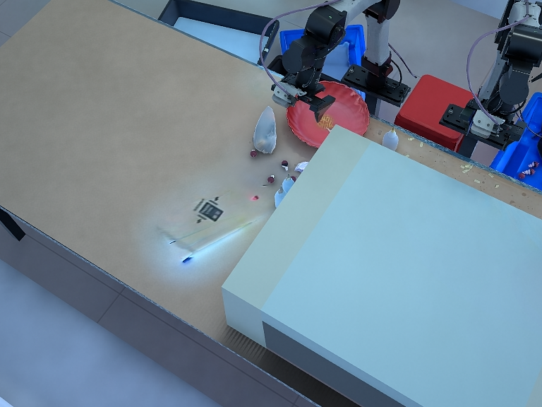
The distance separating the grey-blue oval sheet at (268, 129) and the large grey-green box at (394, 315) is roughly 0.7m.
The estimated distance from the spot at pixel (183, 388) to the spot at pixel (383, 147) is 1.2m.
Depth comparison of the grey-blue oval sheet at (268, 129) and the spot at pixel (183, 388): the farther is the spot at pixel (183, 388).
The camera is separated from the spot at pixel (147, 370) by 2.2m.
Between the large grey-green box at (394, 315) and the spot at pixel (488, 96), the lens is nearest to the large grey-green box at (394, 315).
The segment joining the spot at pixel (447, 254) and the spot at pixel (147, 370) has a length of 1.3m.
